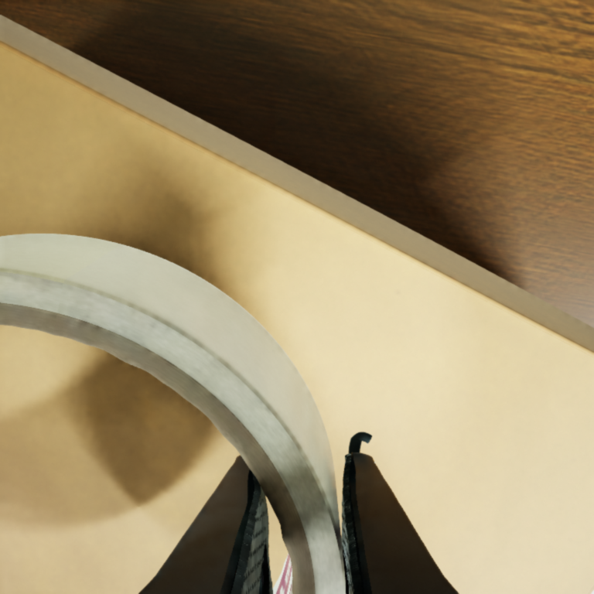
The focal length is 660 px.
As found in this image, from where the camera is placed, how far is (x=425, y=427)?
0.447ft

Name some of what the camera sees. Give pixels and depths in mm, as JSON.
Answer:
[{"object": "white tape roll", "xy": [126, 323], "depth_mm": 76}]

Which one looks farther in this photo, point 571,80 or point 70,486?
point 571,80

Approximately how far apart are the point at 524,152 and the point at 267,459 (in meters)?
0.180

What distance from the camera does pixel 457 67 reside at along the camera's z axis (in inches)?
8.66

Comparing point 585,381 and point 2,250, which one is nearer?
point 2,250

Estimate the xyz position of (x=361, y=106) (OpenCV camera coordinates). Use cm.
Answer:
(2.2, -6.5, 22.3)

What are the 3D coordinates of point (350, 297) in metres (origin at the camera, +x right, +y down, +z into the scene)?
(0.011, 0.000, 0.131)

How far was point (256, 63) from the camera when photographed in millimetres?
222

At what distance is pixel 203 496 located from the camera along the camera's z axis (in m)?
0.141

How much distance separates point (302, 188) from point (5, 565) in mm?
107

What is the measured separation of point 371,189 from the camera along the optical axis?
229mm

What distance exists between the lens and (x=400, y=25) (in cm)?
21.8

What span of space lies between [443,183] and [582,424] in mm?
114

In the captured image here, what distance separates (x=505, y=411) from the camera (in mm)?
135

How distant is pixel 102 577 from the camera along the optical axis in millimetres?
146

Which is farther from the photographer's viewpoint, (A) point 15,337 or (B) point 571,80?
(B) point 571,80

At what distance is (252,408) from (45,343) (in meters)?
0.074
